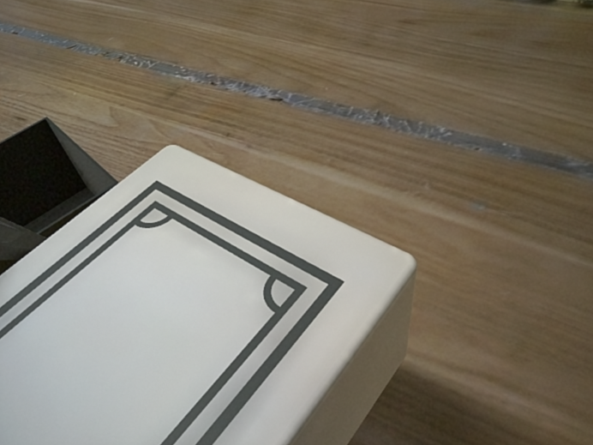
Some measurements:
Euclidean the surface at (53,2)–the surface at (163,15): 19.9 centimeters.
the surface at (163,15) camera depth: 64.0 centimeters.
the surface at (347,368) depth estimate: 13.2 centimeters.
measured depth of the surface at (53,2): 70.9 centimeters.
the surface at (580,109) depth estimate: 43.3 centimeters.
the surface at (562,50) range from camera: 49.3 centimeters.
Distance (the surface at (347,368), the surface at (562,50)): 48.7 centimeters.
